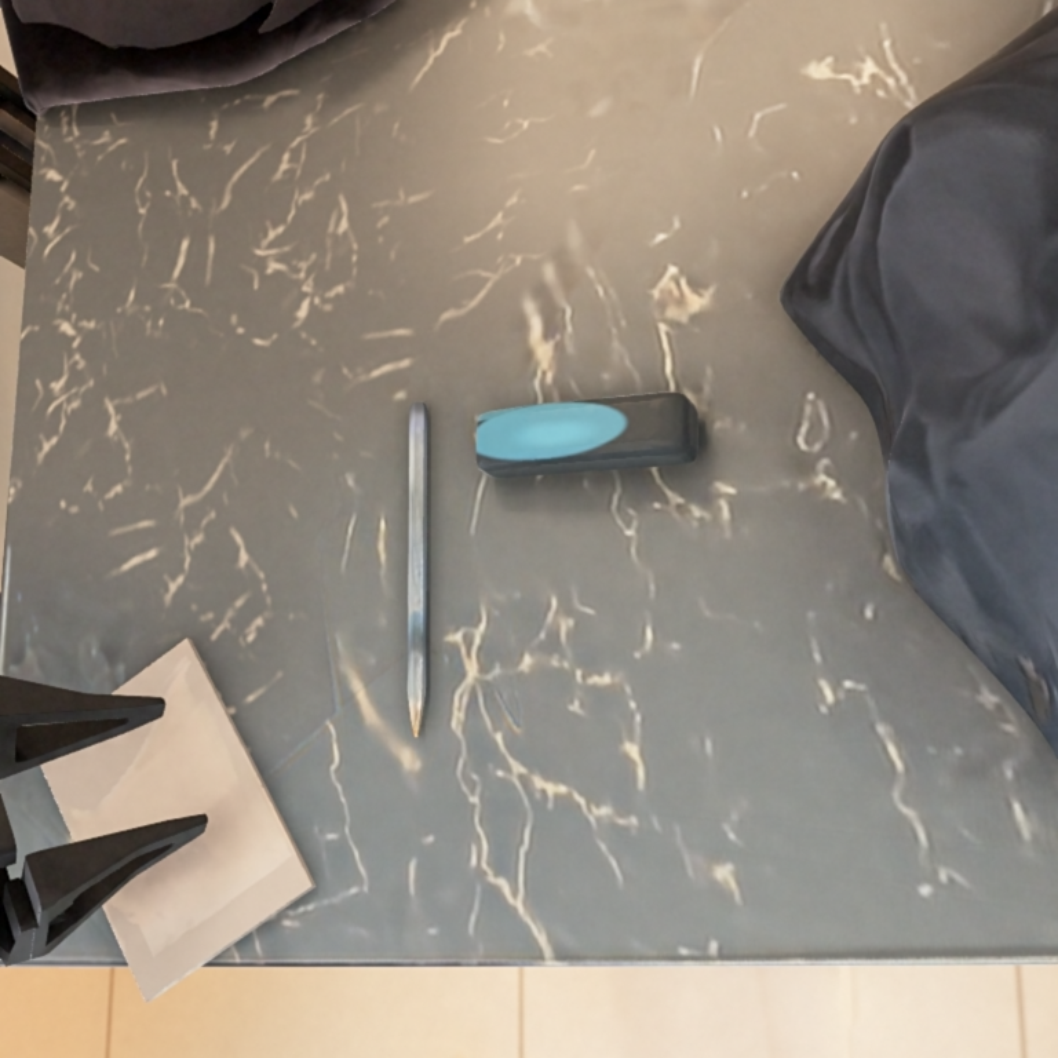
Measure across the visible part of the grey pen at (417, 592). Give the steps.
Physical size ~ 14.3 cm
Opposite edges: (417, 402), (417, 737)
Size in the image = 737 - 402 = 335 px
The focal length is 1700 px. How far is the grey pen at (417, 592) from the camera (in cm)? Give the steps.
Depth = focal length * physical size / size in the image = 1700 * 14.3 / 335 = 72.6 cm
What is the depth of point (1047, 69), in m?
0.606
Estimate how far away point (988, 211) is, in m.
0.594
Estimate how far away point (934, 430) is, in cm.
59.9
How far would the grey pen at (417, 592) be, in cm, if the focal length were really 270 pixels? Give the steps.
Depth = focal length * physical size / size in the image = 270 * 14.3 / 335 = 11.5 cm
